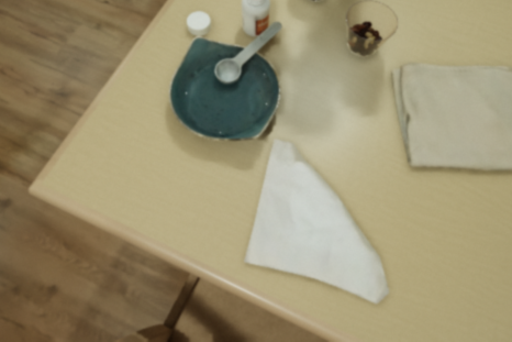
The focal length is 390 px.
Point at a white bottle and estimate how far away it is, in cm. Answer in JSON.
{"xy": [253, 6], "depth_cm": 66.0}
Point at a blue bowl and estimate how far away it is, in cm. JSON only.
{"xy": [225, 109], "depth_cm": 64.4}
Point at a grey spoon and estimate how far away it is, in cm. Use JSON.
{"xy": [230, 70], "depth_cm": 67.1}
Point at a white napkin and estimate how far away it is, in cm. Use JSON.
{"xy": [288, 210], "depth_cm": 58.3}
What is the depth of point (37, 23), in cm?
168.1
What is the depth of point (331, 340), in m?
0.524
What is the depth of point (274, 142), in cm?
62.1
